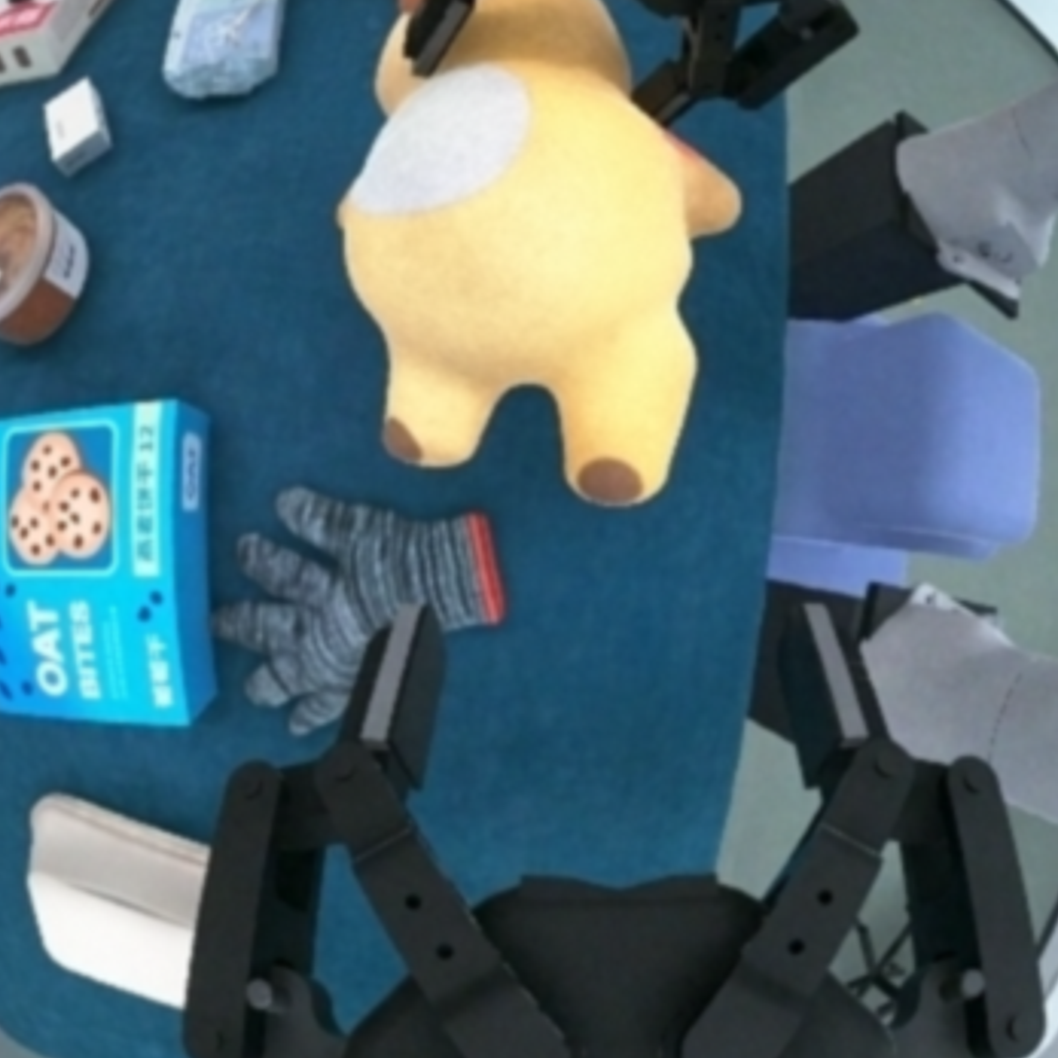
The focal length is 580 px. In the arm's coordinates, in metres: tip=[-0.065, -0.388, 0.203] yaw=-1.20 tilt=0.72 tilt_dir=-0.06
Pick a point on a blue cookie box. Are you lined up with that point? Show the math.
Blue cookie box: at (59, 486)
Spot straight below the gripper: (484, 550)
Gap right in the picture ≈ -0.236 m
Gap up in the picture ≈ 0.041 m
Picture right, in the arm's axes = (cos(yaw), sin(yaw)) = (cos(-1.20), sin(-1.20)) = (0.362, -0.932)
Picture up, in the arm's axes = (-sin(yaw), cos(yaw)) = (0.932, 0.362)
Move = gap right · picture right + gap up · picture up = -0.236 · (0.362, -0.932) + 0.041 · (0.932, 0.362) = (-0.047, 0.235) m
Goal = tip + move = (-0.065, -0.388) + (-0.047, 0.235) = (-0.112, -0.153) m
Length of the move = √((-0.047)² + 0.235²) = 0.240 m
Lined up (within 0.02 m)? 0.240 ≥ 0.02, so no
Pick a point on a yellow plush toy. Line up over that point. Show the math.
Yellow plush toy: at (532, 221)
Spot straight below the gripper: (484, 550)
Gap right in the picture ≈ -0.018 m, ignoring height (the point only appears right of the landing spot because of the viewpoint)
Gap up in the picture ≈ 0.101 m
Picture right, in the arm's axes = (cos(yaw), sin(yaw)) = (cos(-1.20), sin(-1.20)) = (0.362, -0.932)
Picture up, in the arm's axes = (-sin(yaw), cos(yaw)) = (0.932, 0.362)
Move = gap right · picture right + gap up · picture up = -0.018 · (0.362, -0.932) + 0.101 · (0.932, 0.362) = (0.088, 0.053) m
Goal = tip + move = (-0.065, -0.388) + (0.088, 0.053) = (0.023, -0.335) m
Length of the move = √(0.088² + 0.053²) = 0.103 m
Already lined up (within 0.02 m)? 0.103 ≥ 0.02, so no
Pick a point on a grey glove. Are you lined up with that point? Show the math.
Grey glove: at (339, 626)
Spot straight below the gripper: (484, 550)
Gap right in the picture ≈ -0.085 m
Gap up in the picture ≈ -0.040 m
Picture right, in the arm's axes = (cos(yaw), sin(yaw)) = (cos(-1.20), sin(-1.20)) = (0.362, -0.932)
Picture up, in the arm's axes = (-sin(yaw), cos(yaw)) = (0.932, 0.362)
Move = gap right · picture right + gap up · picture up = -0.085 · (0.362, -0.932) + (-0.040) · (0.932, 0.362) = (-0.068, 0.065) m
Goal = tip + move = (-0.065, -0.388) + (-0.068, 0.065) = (-0.133, -0.323) m
Length of the move = √((-0.068)² + 0.065²) = 0.094 m
Lined up (within 0.02 m)? 0.094 ≥ 0.02, so no
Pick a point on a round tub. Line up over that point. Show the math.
Round tub: at (35, 312)
Spot straight below the gripper: (484, 550)
Gap right in the picture ≈ -0.281 m
Gap up in the picture ≈ 0.145 m
Picture right, in the arm's axes = (cos(yaw), sin(yaw)) = (cos(-1.20), sin(-1.20)) = (0.362, -0.932)
Picture up, in the arm's axes = (-sin(yaw), cos(yaw)) = (0.932, 0.362)
Move = gap right · picture right + gap up · picture up = -0.281 · (0.362, -0.932) + 0.145 · (0.932, 0.362) = (0.033, 0.314) m
Goal = tip + move = (-0.065, -0.388) + (0.033, 0.314) = (-0.032, -0.074) m
Length of the move = √(0.033² + 0.314²) = 0.316 m
Already lined up (within 0.02 m)? 0.316 ≥ 0.02, so no
